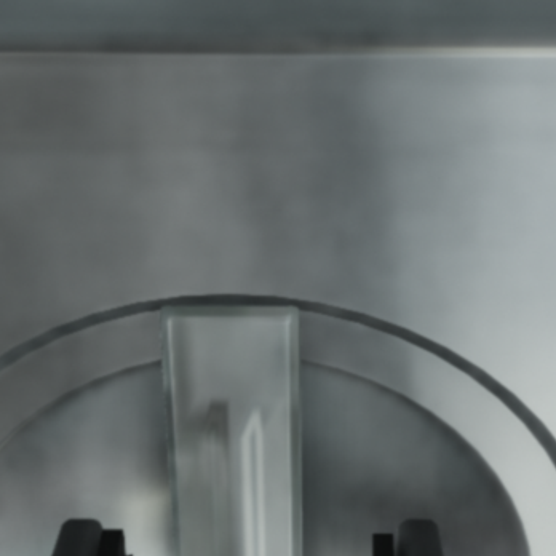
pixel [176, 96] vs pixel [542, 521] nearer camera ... pixel [176, 96]
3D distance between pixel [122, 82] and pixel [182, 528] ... 5 centimeters
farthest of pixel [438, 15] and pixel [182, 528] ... pixel [182, 528]
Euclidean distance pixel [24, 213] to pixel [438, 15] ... 4 centimeters
